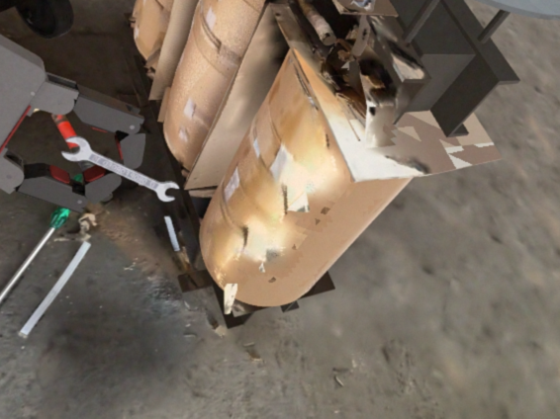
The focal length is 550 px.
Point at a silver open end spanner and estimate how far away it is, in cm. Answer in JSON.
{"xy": [86, 149], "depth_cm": 73.6}
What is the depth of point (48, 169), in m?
0.754
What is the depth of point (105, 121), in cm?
73.0
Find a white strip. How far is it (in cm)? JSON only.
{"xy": [70, 269], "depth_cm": 102.3}
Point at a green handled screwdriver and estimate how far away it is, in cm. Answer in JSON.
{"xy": [58, 212], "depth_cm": 104.2}
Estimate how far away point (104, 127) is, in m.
0.734
